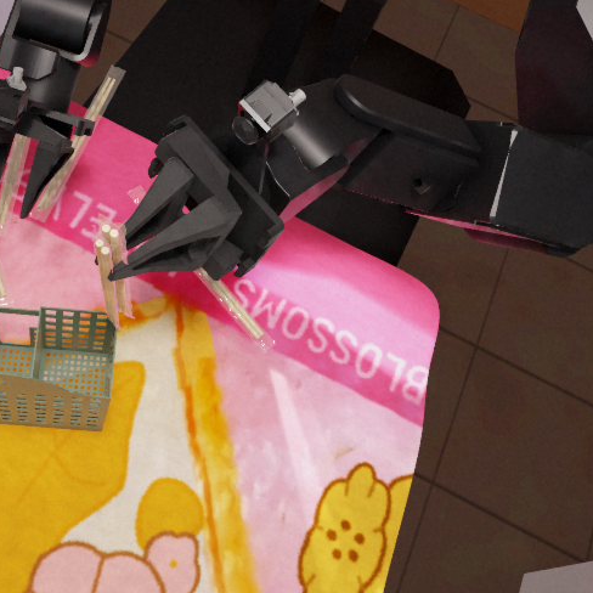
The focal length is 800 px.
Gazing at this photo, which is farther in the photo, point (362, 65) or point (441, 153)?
point (362, 65)

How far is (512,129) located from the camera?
67.6 cm

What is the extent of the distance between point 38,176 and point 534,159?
16.34 inches

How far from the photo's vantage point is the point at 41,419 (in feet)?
2.33

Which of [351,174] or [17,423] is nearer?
[351,174]

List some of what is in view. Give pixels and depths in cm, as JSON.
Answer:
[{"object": "dark green utensil basket", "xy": [12, 384], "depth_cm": 60.4}]

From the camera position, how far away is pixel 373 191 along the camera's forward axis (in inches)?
26.36

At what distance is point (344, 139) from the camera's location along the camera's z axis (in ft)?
1.88

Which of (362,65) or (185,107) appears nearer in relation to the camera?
(185,107)

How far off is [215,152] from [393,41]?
120.1 cm

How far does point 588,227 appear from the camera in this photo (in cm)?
76.4

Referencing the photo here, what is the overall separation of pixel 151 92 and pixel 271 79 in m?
0.22

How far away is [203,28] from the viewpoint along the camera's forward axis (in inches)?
58.93

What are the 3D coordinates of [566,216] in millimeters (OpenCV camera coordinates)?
(229, -70, 740)

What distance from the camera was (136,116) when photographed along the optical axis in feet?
4.50

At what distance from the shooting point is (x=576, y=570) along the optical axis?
4.454 feet

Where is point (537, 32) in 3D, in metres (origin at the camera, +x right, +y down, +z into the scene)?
(0.221, -0.248, 0.787)

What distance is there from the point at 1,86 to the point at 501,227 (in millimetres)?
420
